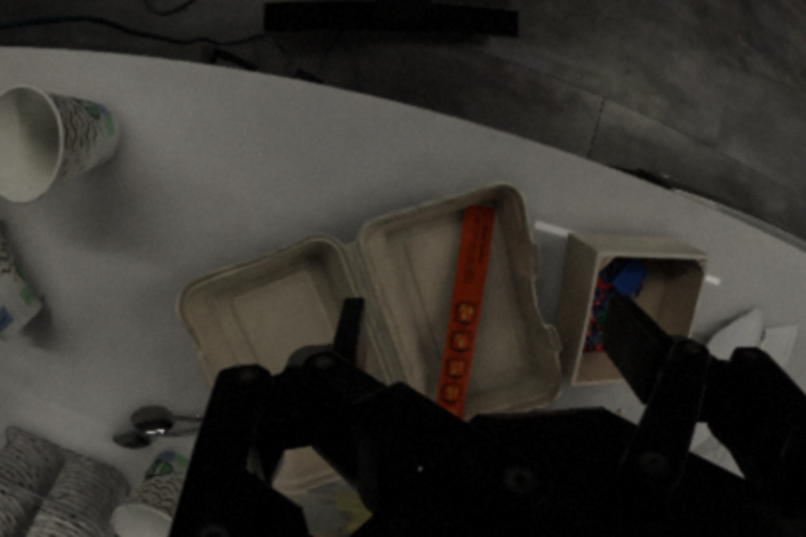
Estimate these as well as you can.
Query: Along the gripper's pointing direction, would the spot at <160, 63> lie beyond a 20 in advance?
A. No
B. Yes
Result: A. No
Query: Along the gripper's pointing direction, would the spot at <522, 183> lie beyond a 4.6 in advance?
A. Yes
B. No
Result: A. Yes
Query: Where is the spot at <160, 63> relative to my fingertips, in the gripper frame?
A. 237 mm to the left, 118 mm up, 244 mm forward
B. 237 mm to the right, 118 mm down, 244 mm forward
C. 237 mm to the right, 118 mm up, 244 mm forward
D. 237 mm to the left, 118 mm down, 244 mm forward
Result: A. 237 mm to the left, 118 mm up, 244 mm forward
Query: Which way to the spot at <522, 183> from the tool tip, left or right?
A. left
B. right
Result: B. right
